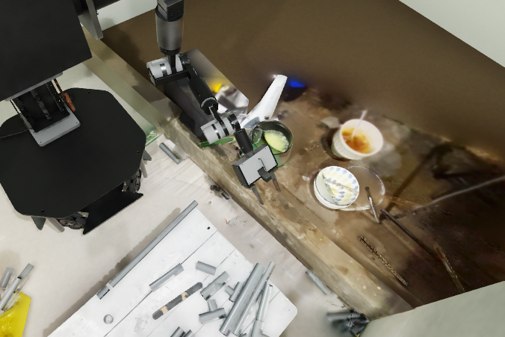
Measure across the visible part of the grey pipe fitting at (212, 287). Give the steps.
Physical size ≈ 10.4 cm
Edges: (202, 297), (228, 274)
Size in the image = √((228 - 202)² + (297 - 274)²) = 35 px
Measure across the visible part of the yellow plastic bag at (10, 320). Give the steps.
Physical size ≈ 10.8 cm
Edges: (2, 313), (23, 332)
Size in the image = √((23 - 2)² + (332 - 313)²) = 28 px
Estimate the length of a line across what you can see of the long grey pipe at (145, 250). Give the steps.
Physical size ≈ 38.5 cm
Edges: (110, 285), (197, 202)
Size in the image = √((197 - 110)² + (285 - 202)²) = 120 px
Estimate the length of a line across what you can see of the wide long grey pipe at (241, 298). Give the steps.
Physical size ≈ 23.6 cm
Edges: (223, 333), (261, 264)
Size in the image = √((261 - 223)² + (333 - 264)²) = 79 px
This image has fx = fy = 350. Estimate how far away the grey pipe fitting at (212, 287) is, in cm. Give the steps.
Distance = focal length · physical size / size in the image = 350 · 10.4 / 35 = 104.0 cm
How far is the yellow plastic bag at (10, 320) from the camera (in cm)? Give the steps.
Distance = focal length · physical size / size in the image = 350 · 10.8 / 28 = 135.0 cm
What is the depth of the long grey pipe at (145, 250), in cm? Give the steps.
Distance = focal length · physical size / size in the image = 350 · 38.5 / 120 = 112.3 cm
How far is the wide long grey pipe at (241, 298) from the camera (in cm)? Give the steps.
Distance = focal length · physical size / size in the image = 350 · 23.6 / 79 = 104.6 cm
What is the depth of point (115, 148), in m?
1.34
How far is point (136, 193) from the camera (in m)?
1.45
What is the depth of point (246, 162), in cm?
116.3
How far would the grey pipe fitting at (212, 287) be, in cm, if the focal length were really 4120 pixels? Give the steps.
Distance = focal length · physical size / size in the image = 4120 · 10.4 / 35 = 1224.2 cm
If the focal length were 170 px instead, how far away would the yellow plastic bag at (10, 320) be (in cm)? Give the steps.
Distance = focal length · physical size / size in the image = 170 · 10.8 / 28 = 65.6 cm
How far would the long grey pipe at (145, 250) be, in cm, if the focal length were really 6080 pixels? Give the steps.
Distance = focal length · physical size / size in the image = 6080 · 38.5 / 120 = 1950.7 cm
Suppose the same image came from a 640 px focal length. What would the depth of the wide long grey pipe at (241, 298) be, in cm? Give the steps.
Distance = focal length · physical size / size in the image = 640 · 23.6 / 79 = 191.2 cm
